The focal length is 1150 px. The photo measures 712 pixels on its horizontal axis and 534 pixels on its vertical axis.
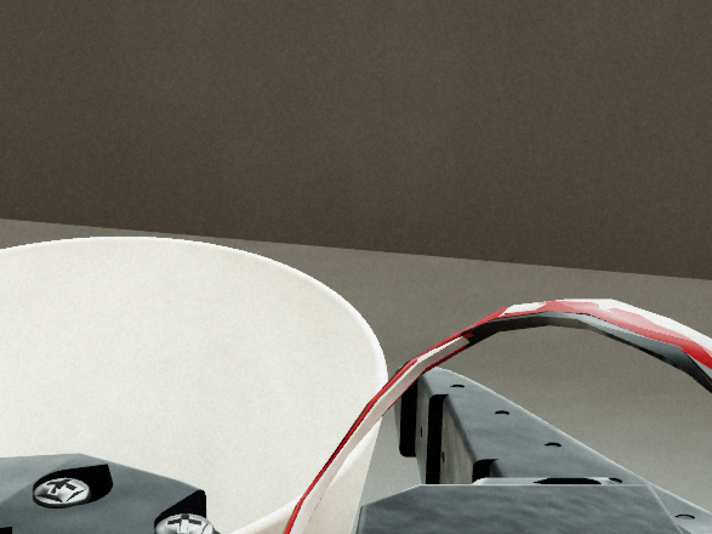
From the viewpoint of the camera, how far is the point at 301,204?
0.779 metres

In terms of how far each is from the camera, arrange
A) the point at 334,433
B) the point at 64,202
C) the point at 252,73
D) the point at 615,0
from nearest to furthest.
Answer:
the point at 334,433, the point at 615,0, the point at 252,73, the point at 64,202

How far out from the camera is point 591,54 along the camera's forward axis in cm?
70.5

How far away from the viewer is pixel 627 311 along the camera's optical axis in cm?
5.9

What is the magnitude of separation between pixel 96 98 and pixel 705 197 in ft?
1.311

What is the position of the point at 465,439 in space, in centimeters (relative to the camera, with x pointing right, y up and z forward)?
(1.1, -1.8, 12.3)

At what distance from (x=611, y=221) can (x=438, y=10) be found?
0.176 metres

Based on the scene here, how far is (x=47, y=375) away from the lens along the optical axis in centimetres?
16.9

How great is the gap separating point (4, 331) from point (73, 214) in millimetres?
665

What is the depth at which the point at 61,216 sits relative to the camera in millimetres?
812

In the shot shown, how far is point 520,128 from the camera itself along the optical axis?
732mm

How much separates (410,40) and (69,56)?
22.8 centimetres

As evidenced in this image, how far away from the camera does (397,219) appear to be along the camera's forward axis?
0.773 m

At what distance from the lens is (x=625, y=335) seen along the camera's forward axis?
0.057 metres

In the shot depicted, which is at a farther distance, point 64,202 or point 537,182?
point 64,202

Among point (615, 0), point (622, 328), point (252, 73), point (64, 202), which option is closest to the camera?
point (622, 328)

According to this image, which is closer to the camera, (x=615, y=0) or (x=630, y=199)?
(x=615, y=0)

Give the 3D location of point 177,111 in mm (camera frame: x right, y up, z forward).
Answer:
(-119, 104, 762)

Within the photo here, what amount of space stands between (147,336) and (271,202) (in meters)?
0.615

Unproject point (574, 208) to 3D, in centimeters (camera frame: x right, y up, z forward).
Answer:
(13.9, 3.8, 75.1)

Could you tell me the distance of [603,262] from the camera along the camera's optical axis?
0.765 meters

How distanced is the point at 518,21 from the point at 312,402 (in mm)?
579

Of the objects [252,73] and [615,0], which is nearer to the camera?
[615,0]
